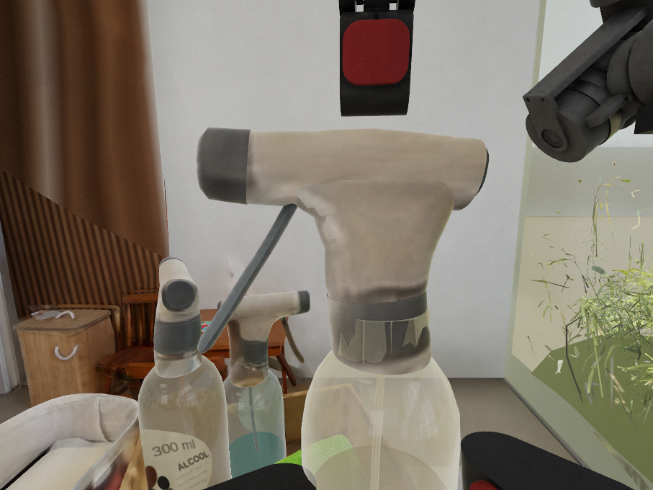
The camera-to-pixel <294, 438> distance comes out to 38.2 centimetres.
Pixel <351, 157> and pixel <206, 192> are 3.8 centimetres apart.
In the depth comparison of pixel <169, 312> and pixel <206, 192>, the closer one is pixel <206, 192>.
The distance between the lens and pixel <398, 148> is 8.5 centimetres.
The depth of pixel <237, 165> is 7.9 centimetres.
